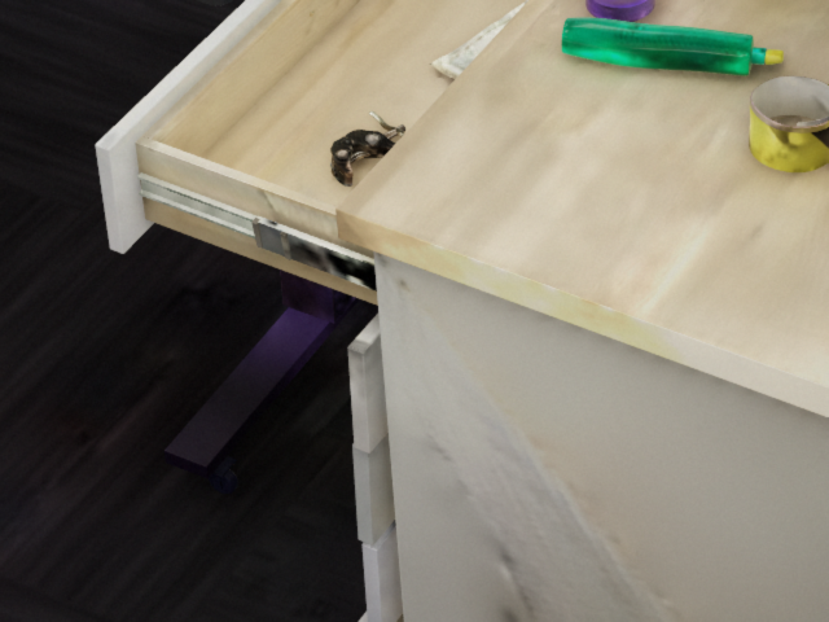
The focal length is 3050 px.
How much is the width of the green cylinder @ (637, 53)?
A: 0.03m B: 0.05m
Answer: B: 0.05m
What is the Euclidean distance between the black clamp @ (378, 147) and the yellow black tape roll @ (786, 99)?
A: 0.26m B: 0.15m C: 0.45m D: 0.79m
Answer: C: 0.45m
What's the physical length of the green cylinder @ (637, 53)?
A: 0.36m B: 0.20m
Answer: B: 0.20m
